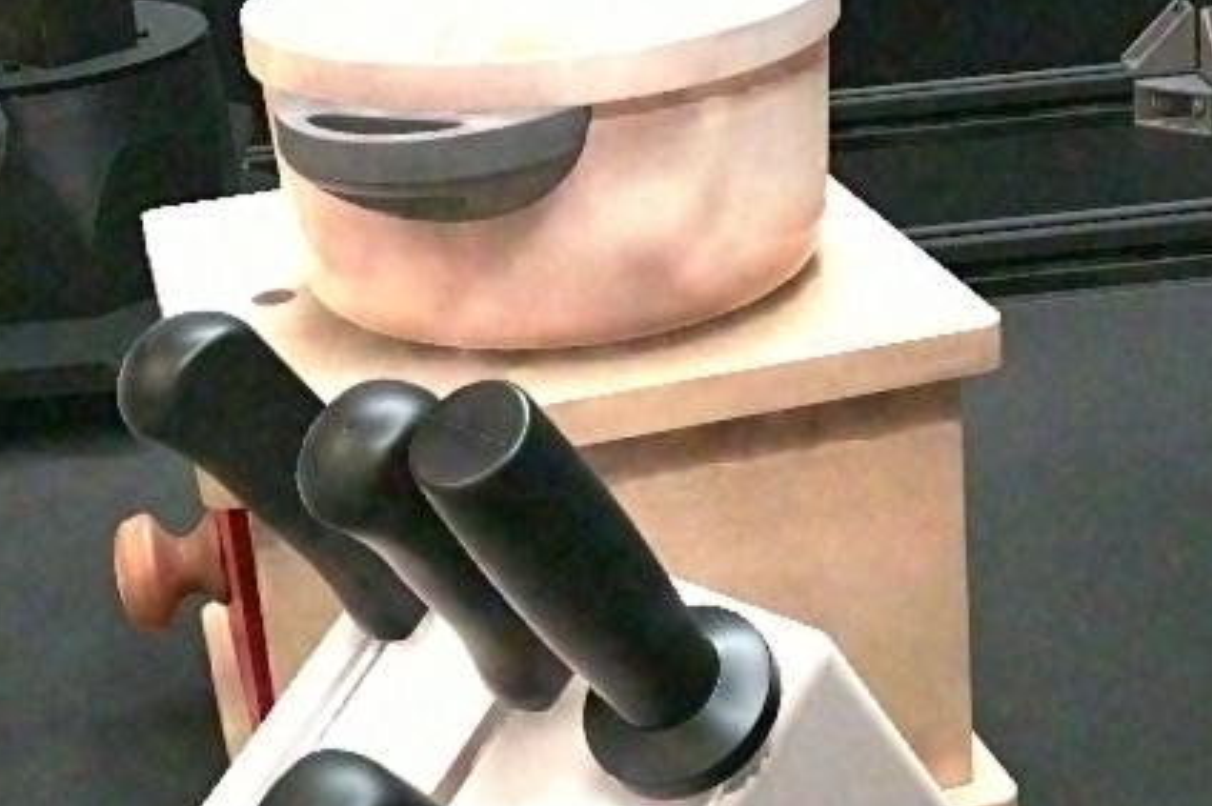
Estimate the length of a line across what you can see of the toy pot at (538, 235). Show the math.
Physical span ~ 10.5 cm
Edge pixels: (277, 162), (828, 107)
Span in pixels = sqrt((828 - 277)**2 + (162 - 107)**2) = 554 px
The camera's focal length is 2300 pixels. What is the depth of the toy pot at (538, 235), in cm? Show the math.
Depth = focal length * physical span / span in pixels = 2300 * 10.5 / 554 = 43.6 cm
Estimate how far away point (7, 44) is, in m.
0.706
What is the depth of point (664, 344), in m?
0.424
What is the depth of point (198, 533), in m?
0.472
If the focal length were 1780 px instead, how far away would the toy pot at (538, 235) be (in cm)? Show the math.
Depth = focal length * physical span / span in pixels = 1780 * 10.5 / 554 = 33.7 cm
